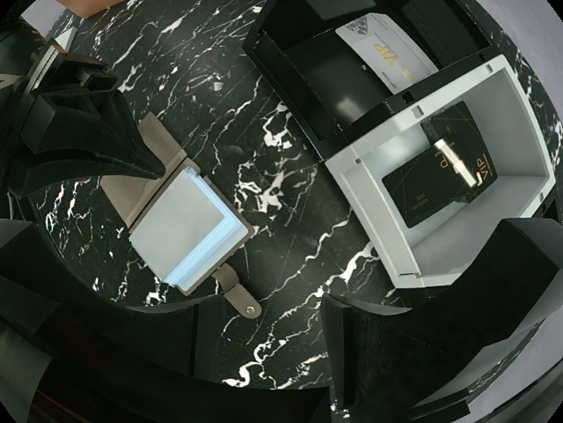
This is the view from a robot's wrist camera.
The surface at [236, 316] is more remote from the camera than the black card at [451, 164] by 5.3 cm.
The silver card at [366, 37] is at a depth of 16.9 cm.
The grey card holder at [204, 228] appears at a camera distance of 18.8 cm.
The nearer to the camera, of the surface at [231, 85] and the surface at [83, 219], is the surface at [231, 85].
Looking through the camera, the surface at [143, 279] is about 22.3 cm away.
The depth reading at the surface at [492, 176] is 16.2 cm.
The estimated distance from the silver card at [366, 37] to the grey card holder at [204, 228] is 23.1 cm.
